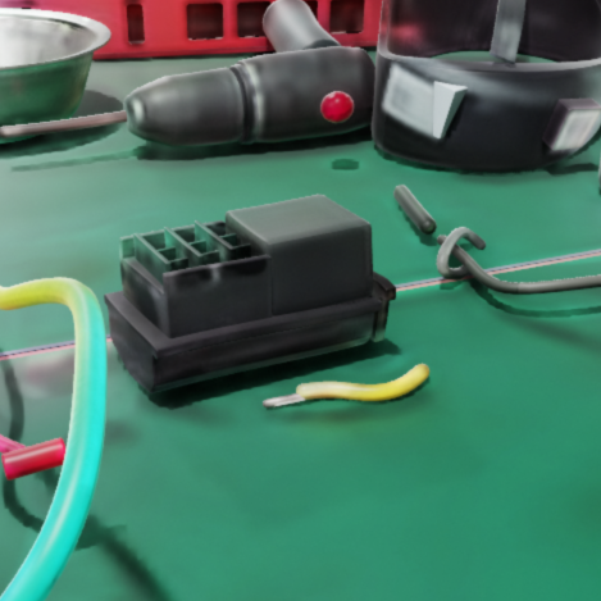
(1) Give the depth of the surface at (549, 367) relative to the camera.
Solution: 37.3 cm
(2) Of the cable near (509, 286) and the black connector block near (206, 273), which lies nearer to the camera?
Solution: The black connector block
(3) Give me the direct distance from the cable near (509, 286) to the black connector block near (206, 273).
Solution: 13.9 cm
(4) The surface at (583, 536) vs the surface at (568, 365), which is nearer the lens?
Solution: The surface at (583, 536)
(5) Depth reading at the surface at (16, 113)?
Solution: 55.6 cm
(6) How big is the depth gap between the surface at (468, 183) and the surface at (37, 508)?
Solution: 24.5 cm
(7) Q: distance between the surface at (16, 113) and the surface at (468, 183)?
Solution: 25.9 cm
